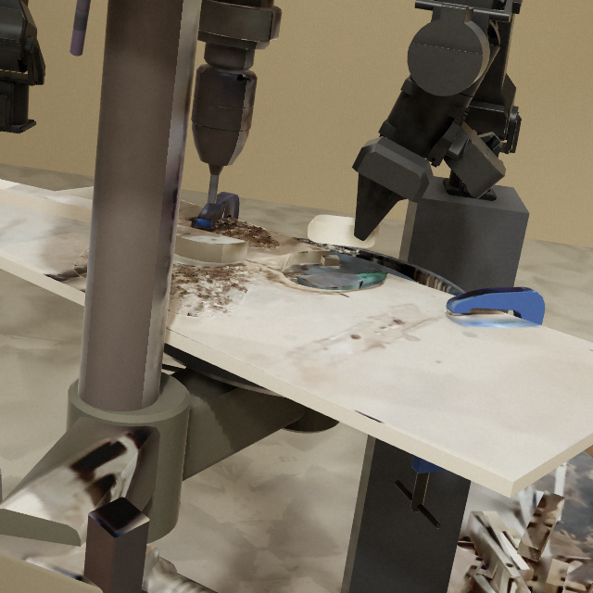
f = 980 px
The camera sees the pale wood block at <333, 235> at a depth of 899 mm.
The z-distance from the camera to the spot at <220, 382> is 814 mm.
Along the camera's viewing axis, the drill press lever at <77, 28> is 907 mm out.
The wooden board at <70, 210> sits 959 mm from the camera.
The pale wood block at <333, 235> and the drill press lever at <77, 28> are 304 mm apart.
